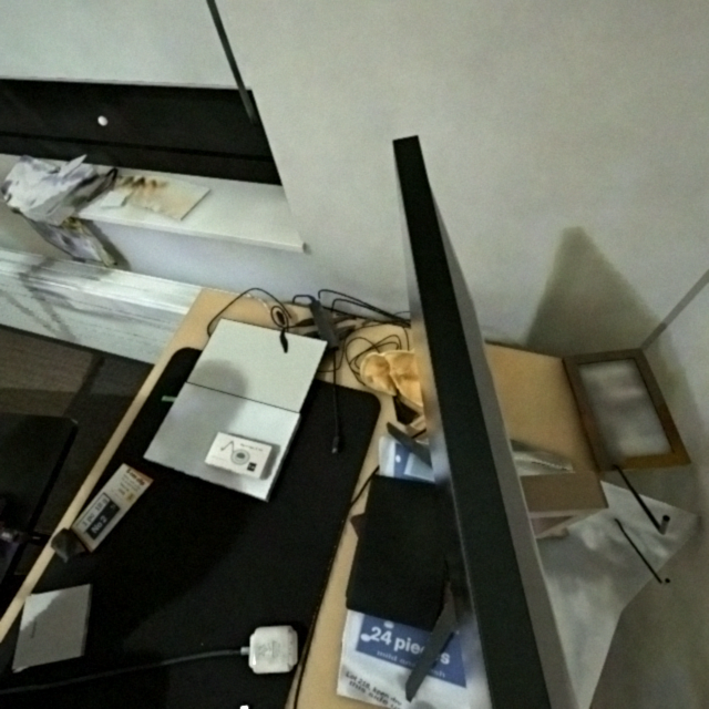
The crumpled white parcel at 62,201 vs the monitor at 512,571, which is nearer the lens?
monitor
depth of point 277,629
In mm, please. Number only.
526
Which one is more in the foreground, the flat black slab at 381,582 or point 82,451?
flat black slab at 381,582
